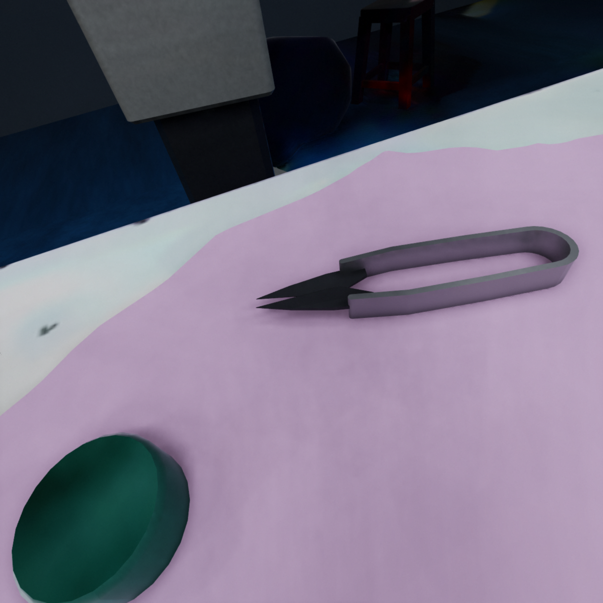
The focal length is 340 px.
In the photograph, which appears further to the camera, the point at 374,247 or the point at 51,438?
the point at 374,247

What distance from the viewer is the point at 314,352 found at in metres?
0.11

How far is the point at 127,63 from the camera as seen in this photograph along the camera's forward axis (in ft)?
1.08

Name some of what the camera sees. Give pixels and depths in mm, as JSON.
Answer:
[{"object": "small thread scissors", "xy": [366, 304], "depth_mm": 109}]

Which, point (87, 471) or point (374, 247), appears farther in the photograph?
point (374, 247)

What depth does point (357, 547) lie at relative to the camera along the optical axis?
2.96 inches

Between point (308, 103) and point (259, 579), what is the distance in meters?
1.91

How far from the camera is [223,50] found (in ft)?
1.10

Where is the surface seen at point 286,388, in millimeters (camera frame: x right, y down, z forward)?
(-4, 26, 102)

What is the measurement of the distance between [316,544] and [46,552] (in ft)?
0.18

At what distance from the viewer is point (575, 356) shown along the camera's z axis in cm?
9.6

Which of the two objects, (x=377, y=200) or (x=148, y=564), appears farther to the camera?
(x=377, y=200)

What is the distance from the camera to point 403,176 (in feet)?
0.55

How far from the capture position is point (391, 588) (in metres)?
0.07

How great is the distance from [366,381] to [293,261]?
60mm

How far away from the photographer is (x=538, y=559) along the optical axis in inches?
2.74

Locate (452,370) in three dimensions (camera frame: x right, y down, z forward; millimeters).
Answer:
(44, 20, 99)

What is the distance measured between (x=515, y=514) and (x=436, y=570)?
21 millimetres
